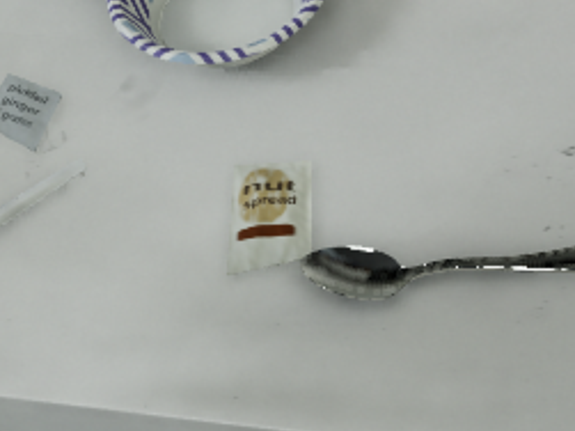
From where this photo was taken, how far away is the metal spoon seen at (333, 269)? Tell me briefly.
1.90 metres or so.
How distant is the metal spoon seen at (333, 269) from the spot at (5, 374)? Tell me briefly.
My estimate is 0.21 metres.
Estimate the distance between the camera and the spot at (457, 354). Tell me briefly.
The depth is 1.86 metres.
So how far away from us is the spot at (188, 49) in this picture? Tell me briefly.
Maybe 2.06 metres.
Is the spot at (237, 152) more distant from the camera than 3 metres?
No.
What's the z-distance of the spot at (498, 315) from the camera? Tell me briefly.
Roughly 1.87 metres from the viewpoint.
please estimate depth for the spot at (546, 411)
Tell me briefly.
Estimated at 1.82 metres.
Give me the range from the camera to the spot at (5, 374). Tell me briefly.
Roughly 1.90 metres from the viewpoint.
